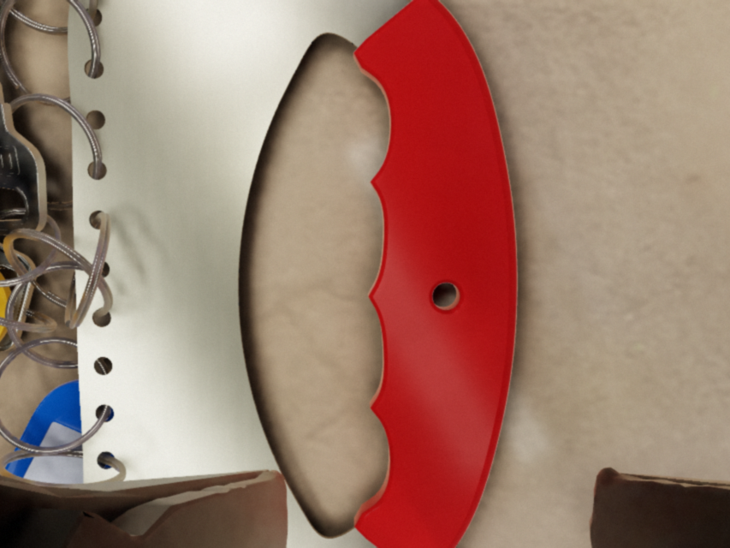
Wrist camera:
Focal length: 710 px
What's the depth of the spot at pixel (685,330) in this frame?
Somewhere near 149 millimeters.
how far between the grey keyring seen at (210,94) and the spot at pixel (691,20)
Around 98 millimeters.
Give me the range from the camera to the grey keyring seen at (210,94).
It's about 140 millimeters away.
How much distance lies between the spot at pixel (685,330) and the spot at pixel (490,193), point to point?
The distance is about 52 millimeters.
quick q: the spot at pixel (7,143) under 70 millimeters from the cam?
no
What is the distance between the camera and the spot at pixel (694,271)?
Close to 147 millimeters.
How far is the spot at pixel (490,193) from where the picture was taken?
Depth: 140 millimeters.
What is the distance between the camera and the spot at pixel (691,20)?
Around 143 millimeters.
